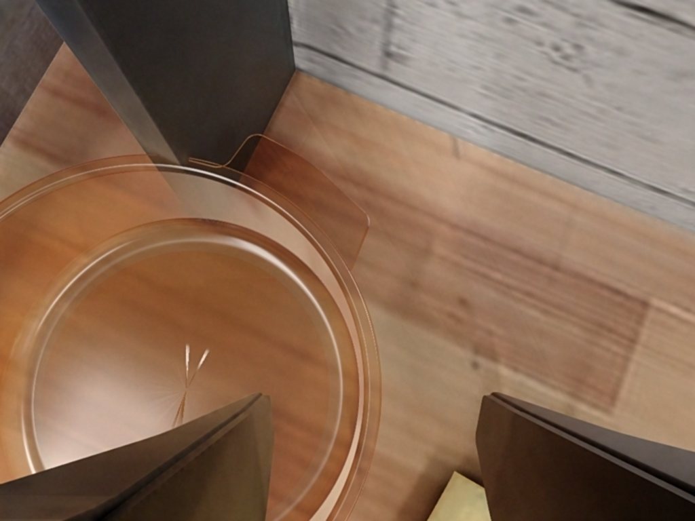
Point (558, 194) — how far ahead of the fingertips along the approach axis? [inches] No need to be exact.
Approximately 3 in
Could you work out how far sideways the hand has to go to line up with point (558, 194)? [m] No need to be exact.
Right: 0.05 m
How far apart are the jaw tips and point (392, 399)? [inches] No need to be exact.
Approximately 2 in
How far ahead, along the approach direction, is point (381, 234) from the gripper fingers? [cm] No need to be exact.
Approximately 6 cm
